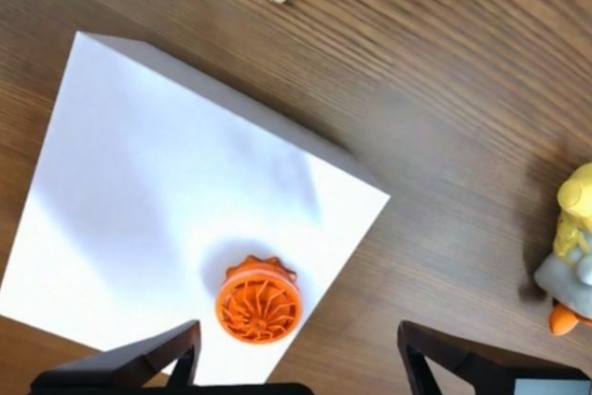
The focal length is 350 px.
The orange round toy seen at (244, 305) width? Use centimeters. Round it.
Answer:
~5 cm
